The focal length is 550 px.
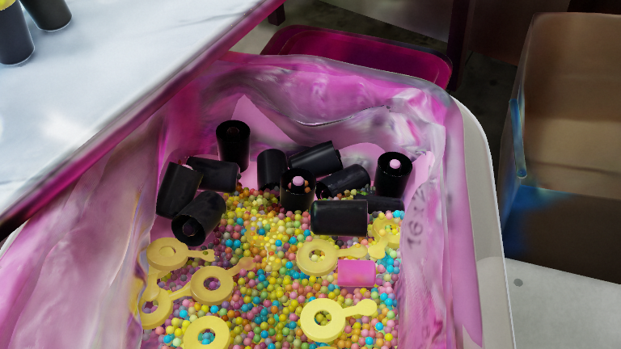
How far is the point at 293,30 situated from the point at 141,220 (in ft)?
2.876

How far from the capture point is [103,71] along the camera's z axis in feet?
1.278

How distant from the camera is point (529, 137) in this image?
33.68 inches

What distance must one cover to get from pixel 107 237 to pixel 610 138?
2.536 feet

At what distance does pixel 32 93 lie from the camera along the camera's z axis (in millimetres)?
380

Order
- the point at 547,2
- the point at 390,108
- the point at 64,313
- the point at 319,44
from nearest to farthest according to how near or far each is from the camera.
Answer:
the point at 64,313
the point at 390,108
the point at 319,44
the point at 547,2

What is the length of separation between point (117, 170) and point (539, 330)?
0.572 metres

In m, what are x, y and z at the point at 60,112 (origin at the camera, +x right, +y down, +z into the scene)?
(-0.167, -0.041, 0.364)

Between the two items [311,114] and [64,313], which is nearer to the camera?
[64,313]

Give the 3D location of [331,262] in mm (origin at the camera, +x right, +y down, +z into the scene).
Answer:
(16, 68, 425)

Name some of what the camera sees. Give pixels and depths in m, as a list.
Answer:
- black tube (328, 219): 0.431 m

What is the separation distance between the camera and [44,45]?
16.39 inches

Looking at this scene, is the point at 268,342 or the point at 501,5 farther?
the point at 501,5

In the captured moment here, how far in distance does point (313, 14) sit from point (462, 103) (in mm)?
581

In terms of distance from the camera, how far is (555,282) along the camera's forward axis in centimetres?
74.0

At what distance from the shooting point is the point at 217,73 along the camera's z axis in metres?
0.465

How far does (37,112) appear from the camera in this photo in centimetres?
36.6

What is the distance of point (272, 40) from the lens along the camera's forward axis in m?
1.169
